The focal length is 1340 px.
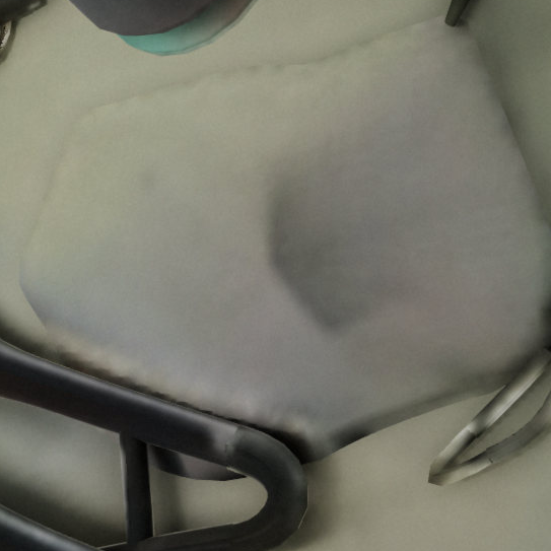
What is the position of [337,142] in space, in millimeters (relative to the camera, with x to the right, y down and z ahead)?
(20, -43, 428)

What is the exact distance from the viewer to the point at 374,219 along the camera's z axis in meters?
0.41

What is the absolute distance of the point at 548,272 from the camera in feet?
1.28

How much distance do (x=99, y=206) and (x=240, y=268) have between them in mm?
87

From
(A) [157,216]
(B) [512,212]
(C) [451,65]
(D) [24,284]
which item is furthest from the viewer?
(D) [24,284]

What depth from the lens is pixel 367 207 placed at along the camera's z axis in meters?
0.41

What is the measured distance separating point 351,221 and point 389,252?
0.051 feet

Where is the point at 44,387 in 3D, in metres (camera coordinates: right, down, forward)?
(-0.080, 0.039, 0.465)

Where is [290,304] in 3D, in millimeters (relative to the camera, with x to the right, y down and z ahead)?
(5, 9, 407)

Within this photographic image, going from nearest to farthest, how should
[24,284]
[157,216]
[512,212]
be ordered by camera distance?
[512,212] → [157,216] → [24,284]

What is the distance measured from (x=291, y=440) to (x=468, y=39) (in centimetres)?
14.0

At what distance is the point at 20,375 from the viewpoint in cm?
47.3

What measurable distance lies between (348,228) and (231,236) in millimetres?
43

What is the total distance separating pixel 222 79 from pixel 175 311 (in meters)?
0.09

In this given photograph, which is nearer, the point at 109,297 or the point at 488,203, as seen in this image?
the point at 488,203

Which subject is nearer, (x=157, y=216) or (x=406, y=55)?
(x=406, y=55)

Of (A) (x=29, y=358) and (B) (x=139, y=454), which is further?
(A) (x=29, y=358)

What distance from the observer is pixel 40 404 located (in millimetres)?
466

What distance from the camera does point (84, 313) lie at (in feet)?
1.57

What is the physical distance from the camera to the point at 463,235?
400 mm

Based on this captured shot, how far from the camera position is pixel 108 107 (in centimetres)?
50.6

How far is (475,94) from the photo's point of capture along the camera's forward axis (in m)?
0.42

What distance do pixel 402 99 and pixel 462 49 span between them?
2.5 centimetres
